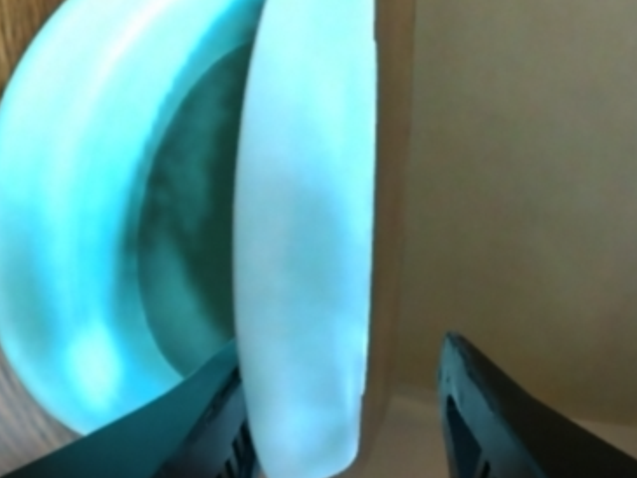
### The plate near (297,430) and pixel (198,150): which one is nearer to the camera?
the plate near (297,430)

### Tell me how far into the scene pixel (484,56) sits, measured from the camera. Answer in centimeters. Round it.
approx. 35 centimeters

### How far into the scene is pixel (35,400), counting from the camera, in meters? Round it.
approx. 0.10 meters

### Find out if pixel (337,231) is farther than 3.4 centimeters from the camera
yes

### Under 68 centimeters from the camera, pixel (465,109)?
yes

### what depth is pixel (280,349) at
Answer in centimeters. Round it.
approx. 8 centimeters

